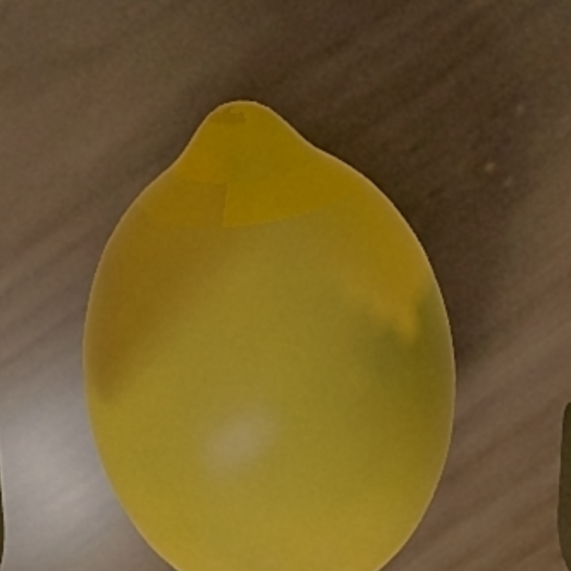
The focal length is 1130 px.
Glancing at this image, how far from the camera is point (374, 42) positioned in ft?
0.646

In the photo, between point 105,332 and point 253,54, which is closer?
point 105,332

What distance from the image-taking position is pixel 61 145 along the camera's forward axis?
0.663ft

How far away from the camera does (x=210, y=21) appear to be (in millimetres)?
196

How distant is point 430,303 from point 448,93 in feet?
0.165

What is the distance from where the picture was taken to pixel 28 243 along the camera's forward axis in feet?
0.679

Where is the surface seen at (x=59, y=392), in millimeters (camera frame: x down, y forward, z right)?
(20, 215, -42)

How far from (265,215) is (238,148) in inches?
0.45

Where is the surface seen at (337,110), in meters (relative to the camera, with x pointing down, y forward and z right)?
(-0.031, 0.200, 0.009)

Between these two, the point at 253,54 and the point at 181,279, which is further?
the point at 253,54

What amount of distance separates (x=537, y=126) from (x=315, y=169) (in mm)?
58

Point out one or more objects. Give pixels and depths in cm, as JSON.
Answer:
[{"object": "yellow lemon", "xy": [289, 439], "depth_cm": 15.3}]

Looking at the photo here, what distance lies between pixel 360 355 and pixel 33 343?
81mm

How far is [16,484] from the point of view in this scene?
8.64 inches

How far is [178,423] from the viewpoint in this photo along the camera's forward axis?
0.155 m

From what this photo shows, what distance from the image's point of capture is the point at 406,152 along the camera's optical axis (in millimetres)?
202

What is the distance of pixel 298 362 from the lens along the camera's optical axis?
0.152 meters
